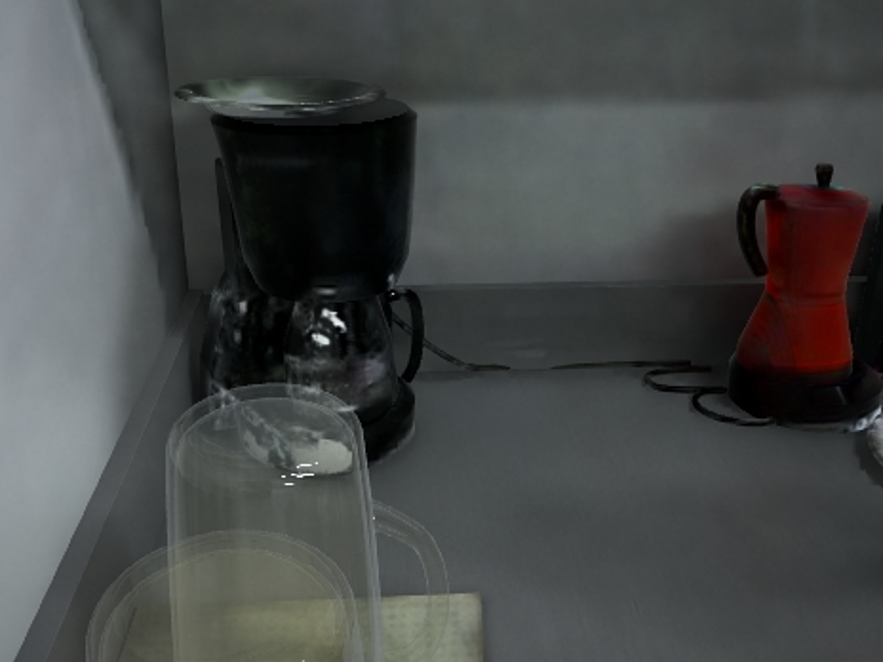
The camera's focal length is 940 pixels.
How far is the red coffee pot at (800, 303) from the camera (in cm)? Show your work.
Real size ≈ 19.9 cm
Edges: (784, 382), (805, 182)
Size in the image = √((805 - 784)² + (382 - 182)²) = 201 px
Distance = focal length · real size / size in the image = 940 · 19.9 / 201 = 93.1 cm
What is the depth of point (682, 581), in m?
0.727
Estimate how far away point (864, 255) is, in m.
1.065
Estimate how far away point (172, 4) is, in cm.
91.5
